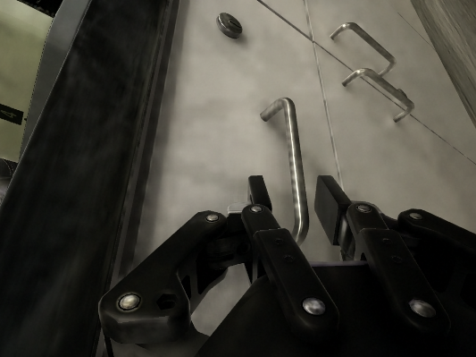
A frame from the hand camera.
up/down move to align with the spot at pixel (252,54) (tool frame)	Up by 7 centimetres
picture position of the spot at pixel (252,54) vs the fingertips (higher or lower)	Higher
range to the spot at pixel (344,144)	29 centimetres
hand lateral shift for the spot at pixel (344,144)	Right by 7 centimetres
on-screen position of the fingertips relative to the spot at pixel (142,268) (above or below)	Above
